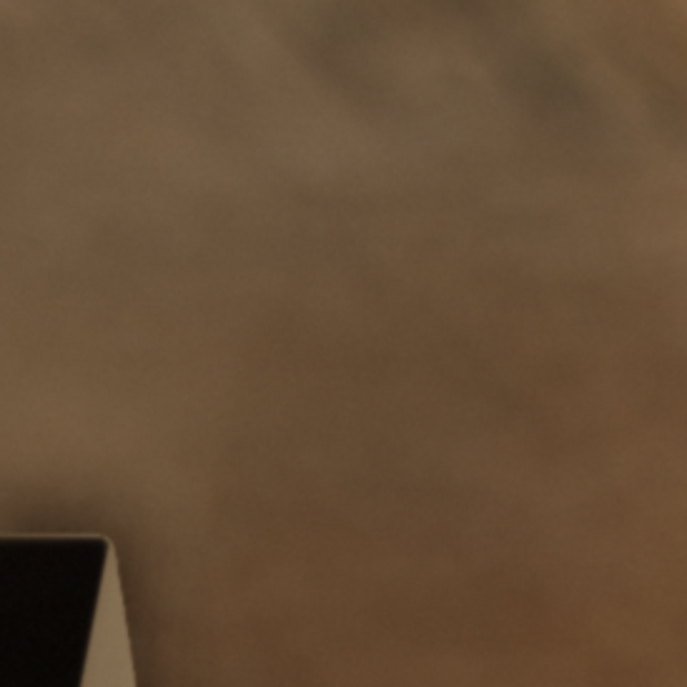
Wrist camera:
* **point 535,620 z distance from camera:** 13 centimeters
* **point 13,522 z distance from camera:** 12 centimeters
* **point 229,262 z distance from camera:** 12 centimeters
